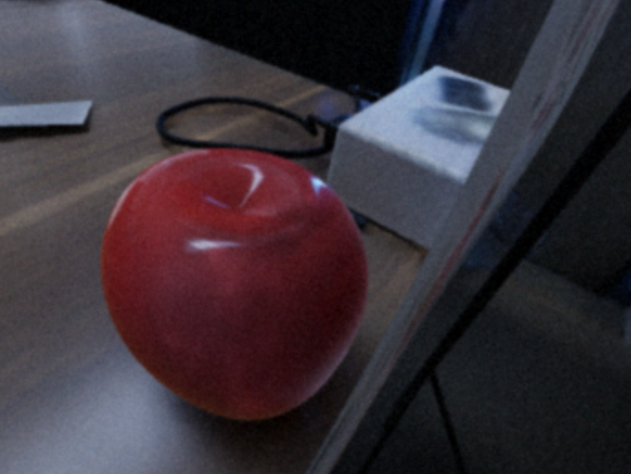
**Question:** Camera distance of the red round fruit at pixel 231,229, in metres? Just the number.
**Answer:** 0.073

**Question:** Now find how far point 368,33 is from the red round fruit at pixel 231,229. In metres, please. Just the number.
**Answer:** 1.551

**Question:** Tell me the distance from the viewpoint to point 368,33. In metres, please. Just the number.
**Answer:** 1.402

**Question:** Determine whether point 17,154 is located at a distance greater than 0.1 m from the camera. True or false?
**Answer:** true

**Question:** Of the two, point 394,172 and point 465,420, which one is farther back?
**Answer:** point 465,420

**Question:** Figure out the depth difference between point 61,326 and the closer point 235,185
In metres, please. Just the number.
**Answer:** 0.037

